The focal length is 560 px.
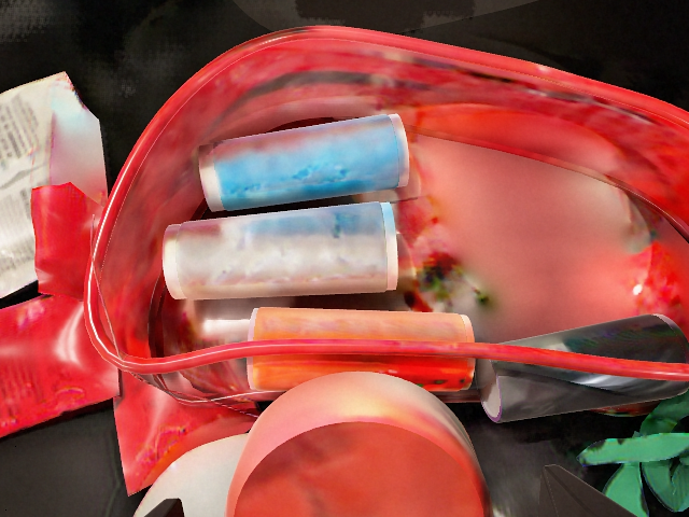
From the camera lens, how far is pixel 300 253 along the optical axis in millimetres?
133

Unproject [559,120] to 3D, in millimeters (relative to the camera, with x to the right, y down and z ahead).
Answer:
(59, -38, 156)

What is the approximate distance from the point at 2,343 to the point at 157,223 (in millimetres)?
54

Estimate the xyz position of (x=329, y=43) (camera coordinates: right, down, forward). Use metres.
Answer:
(-0.004, -0.057, 0.151)

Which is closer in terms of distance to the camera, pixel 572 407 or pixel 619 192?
pixel 572 407

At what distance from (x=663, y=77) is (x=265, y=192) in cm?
13.7

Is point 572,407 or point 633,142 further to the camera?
point 633,142

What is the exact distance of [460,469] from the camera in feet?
0.34

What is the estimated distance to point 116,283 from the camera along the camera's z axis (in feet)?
0.45

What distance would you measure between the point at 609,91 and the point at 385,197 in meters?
0.06

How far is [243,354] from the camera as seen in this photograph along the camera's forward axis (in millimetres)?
120

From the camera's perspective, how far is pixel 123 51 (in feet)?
0.64

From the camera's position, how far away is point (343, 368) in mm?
124

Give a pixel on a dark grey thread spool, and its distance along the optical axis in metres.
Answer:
(516, 392), 0.125 metres

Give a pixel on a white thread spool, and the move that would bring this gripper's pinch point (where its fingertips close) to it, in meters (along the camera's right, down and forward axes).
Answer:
[275,248], offset (-0.020, -0.050, 0.026)

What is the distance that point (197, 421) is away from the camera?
146 millimetres

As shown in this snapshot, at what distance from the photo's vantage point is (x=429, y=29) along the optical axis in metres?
0.20

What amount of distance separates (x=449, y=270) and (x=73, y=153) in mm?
120
